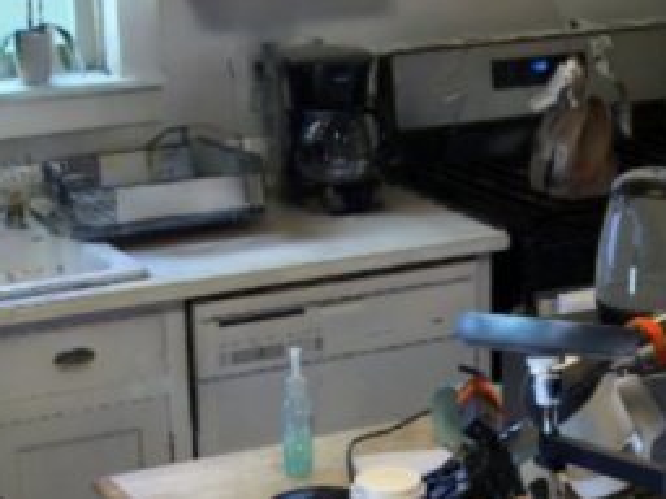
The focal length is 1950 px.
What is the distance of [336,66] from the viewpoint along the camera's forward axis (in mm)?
3985

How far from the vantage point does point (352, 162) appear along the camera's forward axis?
13.191 feet

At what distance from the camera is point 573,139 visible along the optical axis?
12.949ft

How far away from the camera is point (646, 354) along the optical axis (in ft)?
7.039

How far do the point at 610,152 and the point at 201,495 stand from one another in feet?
5.540

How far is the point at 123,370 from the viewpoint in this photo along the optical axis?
141.48 inches

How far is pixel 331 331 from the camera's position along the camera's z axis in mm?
3751

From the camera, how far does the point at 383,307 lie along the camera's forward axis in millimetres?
3791

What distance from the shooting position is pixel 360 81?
13.215ft

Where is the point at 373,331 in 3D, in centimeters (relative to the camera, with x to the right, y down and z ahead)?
(7.8, 15.9, 379.2)

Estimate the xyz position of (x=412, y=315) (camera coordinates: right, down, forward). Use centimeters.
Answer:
(15.6, 13.0, 382.4)

